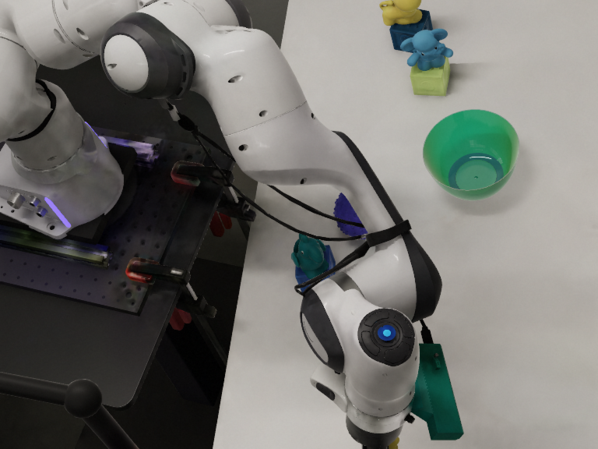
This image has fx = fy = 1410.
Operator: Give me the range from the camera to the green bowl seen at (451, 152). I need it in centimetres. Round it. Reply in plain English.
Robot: The depth is 227 cm.
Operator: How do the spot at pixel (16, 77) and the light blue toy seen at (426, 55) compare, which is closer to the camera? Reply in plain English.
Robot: The spot at pixel (16, 77).
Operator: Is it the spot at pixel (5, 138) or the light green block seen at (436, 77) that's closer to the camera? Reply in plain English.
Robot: The closer one is the spot at pixel (5, 138).
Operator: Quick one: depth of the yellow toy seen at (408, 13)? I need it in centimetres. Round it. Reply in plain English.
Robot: Maybe 235 cm.
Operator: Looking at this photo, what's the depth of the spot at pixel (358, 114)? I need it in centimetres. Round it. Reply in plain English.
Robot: The spot at pixel (358, 114) sits about 238 cm away.
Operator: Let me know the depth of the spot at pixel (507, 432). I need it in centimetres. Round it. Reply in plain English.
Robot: It's roughly 203 cm from the lens.
